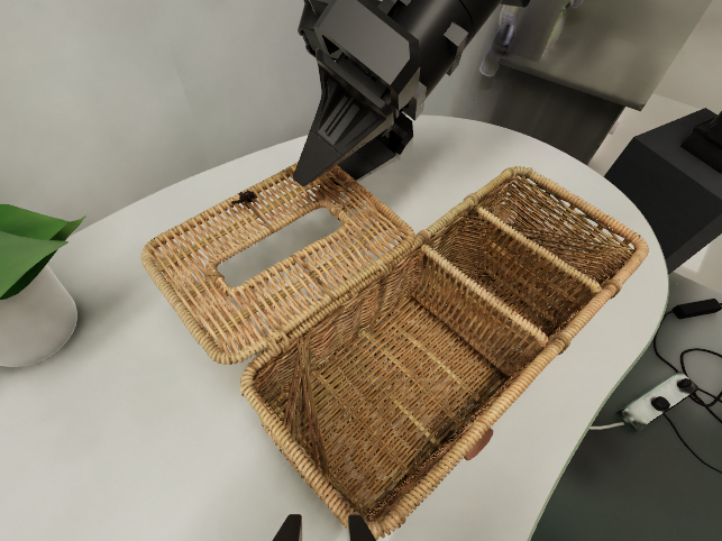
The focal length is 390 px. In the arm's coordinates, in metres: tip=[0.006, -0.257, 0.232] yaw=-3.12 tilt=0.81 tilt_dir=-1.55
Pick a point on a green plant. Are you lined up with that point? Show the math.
Green plant: pixel (0, 263)
Spot straight below the gripper: (329, 532)
Error right in the image ~ -0.194 m
Error up in the image ~ 0.139 m
Image right, in the arm's axes = (cos(yaw), sin(yaw)) = (cos(-3.12), sin(-3.12)) = (-1.000, -0.022)
Image up, in the arm's axes = (-sin(yaw), cos(yaw)) = (0.022, -1.000)
Move = error right * image right + error up * image up = -0.194 * (-1.000, -0.022) + 0.139 * (0.022, -1.000) = (0.197, -0.135) m
Goal = tip + move = (0.006, -0.257) + (0.197, -0.135) = (0.203, -0.392) m
Length of the move = sqrt(0.197**2 + (-0.135)**2) = 0.239 m
Lined up (within 0.02 m)? 0.239 >= 0.02, so no
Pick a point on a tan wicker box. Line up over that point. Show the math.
Tan wicker box: pixel (465, 225)
Spot straight below the gripper: (329, 532)
Error right in the image ~ 0.120 m
Error up in the image ~ 0.231 m
Image right, in the arm's axes = (cos(yaw), sin(yaw)) = (cos(-3.12), sin(-3.12)) = (-1.000, -0.022)
Image up, in the arm's axes = (-sin(yaw), cos(yaw)) = (0.022, -1.000)
Move = error right * image right + error up * image up = 0.120 * (-1.000, -0.022) + 0.231 * (0.022, -1.000) = (-0.115, -0.234) m
Goal = tip + move = (0.006, -0.257) + (-0.115, -0.234) = (-0.109, -0.491) m
Length of the move = sqrt((-0.115)**2 + (-0.234)**2) = 0.261 m
Lined up to begin with (within 0.02 m)? 0.261 >= 0.02, so no
